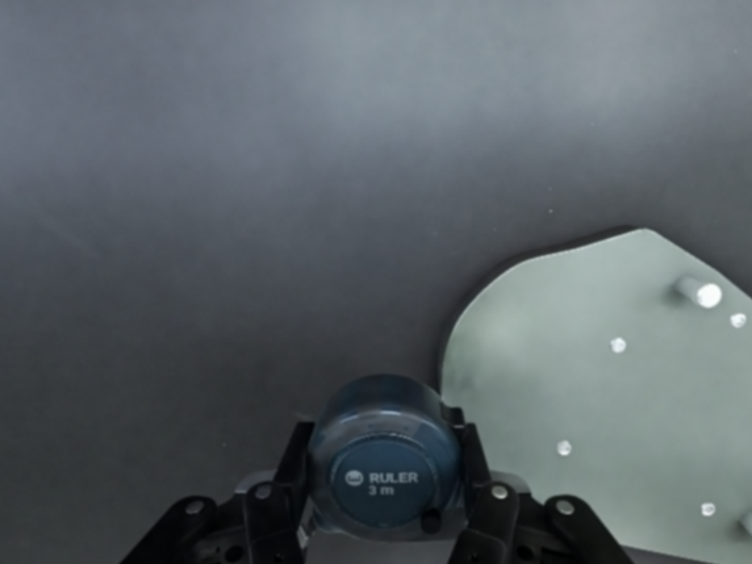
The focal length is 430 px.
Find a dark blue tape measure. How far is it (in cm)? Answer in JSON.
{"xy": [409, 433], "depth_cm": 15.3}
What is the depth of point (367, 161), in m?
0.240
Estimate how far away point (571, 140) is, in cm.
24.1
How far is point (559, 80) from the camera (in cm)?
23.6
